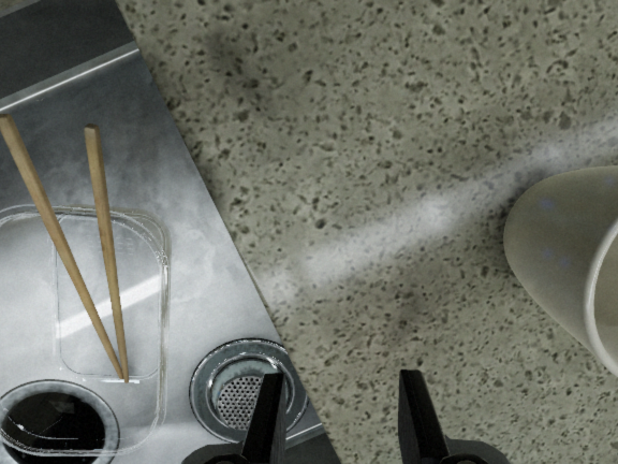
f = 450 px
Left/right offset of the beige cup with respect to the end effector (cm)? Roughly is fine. 15 to the right
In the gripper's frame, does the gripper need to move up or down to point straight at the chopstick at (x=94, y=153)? up
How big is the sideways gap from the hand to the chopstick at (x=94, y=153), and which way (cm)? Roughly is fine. 14 to the left
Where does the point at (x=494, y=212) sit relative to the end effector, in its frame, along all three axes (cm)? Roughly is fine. 9 to the right, 3 up and 13 forward
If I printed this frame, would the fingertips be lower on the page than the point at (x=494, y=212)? yes
